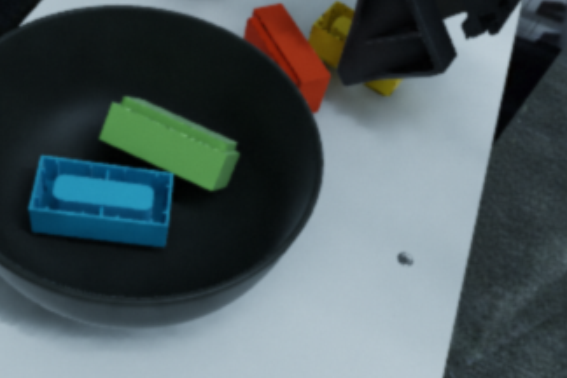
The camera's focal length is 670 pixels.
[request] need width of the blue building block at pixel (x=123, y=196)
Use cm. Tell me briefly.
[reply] Around 3.7 cm, I'd say.
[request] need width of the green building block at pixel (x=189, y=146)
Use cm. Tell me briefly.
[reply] Around 2.8 cm, I'd say.
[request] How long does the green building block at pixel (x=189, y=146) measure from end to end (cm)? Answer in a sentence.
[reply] My estimate is 6.8 cm.
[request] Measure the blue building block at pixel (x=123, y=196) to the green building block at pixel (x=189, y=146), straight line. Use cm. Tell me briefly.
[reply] Close to 4.1 cm.
